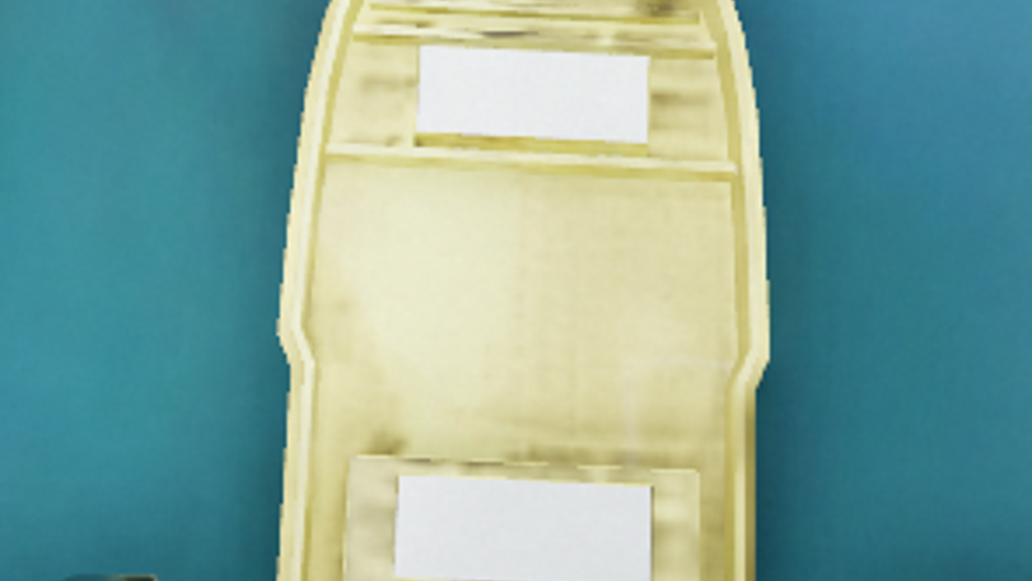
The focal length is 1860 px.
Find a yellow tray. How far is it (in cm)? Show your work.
Location: (446, 218)
Endpoints: (287, 465), (755, 465)
Apparent span = 755 − 287 = 468 px
Actual span ≈ 3.0 cm
Distance = focal length × actual span / apparent span = 1860 × 3.0 / 468 = 11.9 cm
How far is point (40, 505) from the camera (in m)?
0.12
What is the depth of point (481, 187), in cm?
12.6
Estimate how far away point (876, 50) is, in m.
0.13
